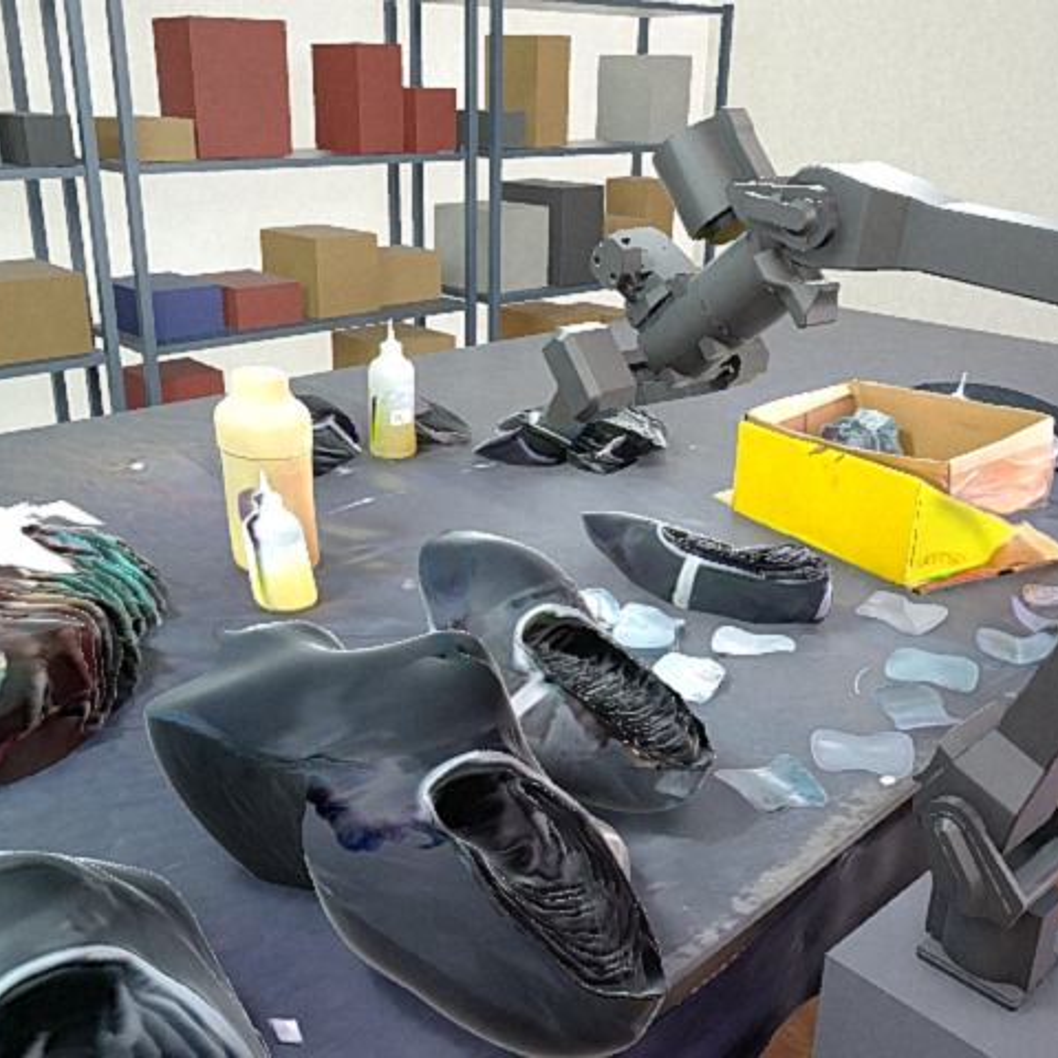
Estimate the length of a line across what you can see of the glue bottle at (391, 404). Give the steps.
True size ~ 18.3 cm
Opposite edges: (389, 326), (393, 458)
Size in pixels = sqrt((393 - 389)**2 + (458 - 326)**2) = 132 px
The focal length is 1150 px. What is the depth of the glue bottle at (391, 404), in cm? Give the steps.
Distance from the camera = focal length * true size / size in pixels = 1150 * 18.3 / 132 = 159.4 cm
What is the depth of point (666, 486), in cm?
151.5
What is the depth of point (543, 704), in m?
0.833
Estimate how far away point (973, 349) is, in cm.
232.7
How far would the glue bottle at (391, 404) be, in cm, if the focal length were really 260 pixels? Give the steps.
Distance from the camera = focal length * true size / size in pixels = 260 * 18.3 / 132 = 36.0 cm
